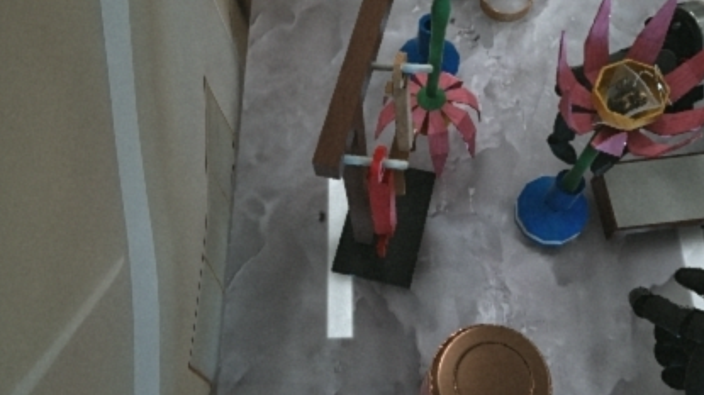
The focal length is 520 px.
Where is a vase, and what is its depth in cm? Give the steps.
Position in the image: (553, 209)
Opposite edges: (514, 207), (588, 207)
Span in the image = 588 - 514 = 74 px
Actual span ≈ 8.7 cm
Depth = focal length × actual span / span in the image = 520 × 8.7 / 74 = 61.1 cm
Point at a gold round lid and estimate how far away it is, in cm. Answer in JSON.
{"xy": [514, 375], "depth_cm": 41.8}
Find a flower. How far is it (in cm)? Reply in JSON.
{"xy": [592, 55], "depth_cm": 45.1}
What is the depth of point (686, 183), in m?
0.630
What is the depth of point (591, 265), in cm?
64.5
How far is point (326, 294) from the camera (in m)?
0.646
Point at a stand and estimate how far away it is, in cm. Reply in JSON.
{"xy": [360, 234], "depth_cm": 62.9}
